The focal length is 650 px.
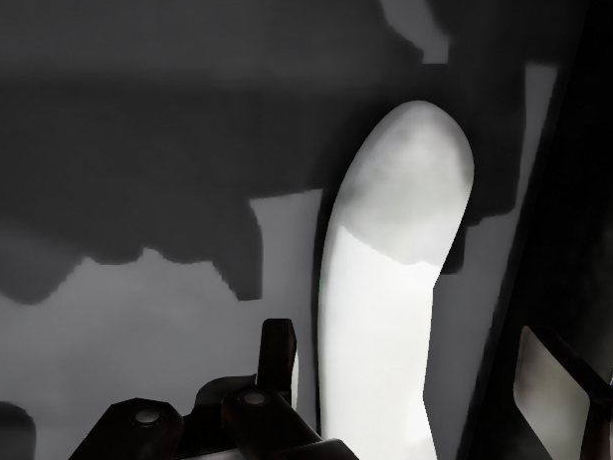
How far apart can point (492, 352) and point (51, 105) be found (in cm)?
15.6

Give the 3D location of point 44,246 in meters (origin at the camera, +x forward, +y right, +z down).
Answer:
(0.173, -0.070, 0.004)

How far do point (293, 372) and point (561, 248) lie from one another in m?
0.100

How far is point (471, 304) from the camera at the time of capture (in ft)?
0.693

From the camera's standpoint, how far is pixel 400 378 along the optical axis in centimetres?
18.9

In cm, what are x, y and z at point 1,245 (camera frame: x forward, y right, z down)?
(17.0, -8.0, 0.4)

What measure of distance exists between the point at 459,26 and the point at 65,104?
0.359ft

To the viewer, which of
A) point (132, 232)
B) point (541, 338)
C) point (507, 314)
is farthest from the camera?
point (507, 314)

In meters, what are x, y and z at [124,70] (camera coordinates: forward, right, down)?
(0.166, -0.046, -0.041)

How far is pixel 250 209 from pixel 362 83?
4.7 centimetres

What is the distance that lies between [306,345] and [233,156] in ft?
0.207

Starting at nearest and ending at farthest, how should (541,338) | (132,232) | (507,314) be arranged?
(541,338)
(132,232)
(507,314)

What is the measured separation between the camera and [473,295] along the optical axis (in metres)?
0.210

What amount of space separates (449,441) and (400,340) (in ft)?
0.200

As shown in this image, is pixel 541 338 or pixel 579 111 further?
pixel 579 111

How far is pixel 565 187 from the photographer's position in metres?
0.193

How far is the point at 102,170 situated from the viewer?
17.2 centimetres

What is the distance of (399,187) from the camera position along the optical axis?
17.3cm

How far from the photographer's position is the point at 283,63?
17.6 centimetres

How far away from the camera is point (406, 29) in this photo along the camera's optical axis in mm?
181

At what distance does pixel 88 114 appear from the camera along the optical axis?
0.167m

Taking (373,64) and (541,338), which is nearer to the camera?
(541,338)

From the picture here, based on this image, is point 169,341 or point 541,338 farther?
point 169,341
